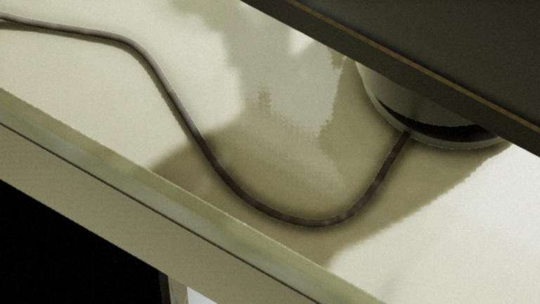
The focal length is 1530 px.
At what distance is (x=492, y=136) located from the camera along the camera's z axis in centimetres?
106.0

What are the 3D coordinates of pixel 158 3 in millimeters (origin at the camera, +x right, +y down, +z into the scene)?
(-82, -108, 1117)

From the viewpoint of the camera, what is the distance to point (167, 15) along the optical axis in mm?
1114

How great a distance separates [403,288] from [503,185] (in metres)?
0.105

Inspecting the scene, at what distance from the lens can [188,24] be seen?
111.1cm

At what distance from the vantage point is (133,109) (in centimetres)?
108.2

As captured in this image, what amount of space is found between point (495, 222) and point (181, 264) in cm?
22.1

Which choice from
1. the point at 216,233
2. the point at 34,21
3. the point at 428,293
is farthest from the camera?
the point at 34,21

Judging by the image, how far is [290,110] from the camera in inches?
42.70

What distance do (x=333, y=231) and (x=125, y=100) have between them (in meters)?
0.177

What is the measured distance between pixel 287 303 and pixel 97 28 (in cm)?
28.0

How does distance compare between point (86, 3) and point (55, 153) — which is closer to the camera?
point (55, 153)

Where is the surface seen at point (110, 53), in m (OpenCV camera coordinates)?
(-0.115, -0.071, 1.100)

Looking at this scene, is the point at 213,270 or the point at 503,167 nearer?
the point at 213,270

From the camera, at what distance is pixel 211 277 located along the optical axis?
987mm

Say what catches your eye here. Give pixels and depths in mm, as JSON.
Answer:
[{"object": "power cord", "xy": [155, 67], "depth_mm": 1089}]

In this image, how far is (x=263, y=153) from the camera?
107.0 cm

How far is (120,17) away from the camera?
111.2 centimetres
